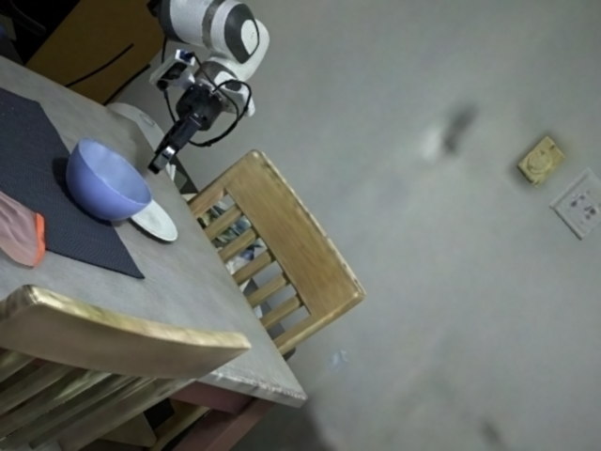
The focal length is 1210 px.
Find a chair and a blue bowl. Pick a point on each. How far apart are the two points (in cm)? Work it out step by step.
Chair: at (75, 326), depth ≈ 138.8 cm
Blue bowl: at (88, 162), depth ≈ 198.8 cm
Offset across the image ≈ 23.7 cm
Depth offset = 198.8 - 138.8 = 60.0 cm
Distance = √(offset across the image² + depth offset²) = √(23.7² + 60.0²) = 64.5 cm
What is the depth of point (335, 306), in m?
2.184
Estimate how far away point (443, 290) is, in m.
2.902
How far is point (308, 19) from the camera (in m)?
3.432
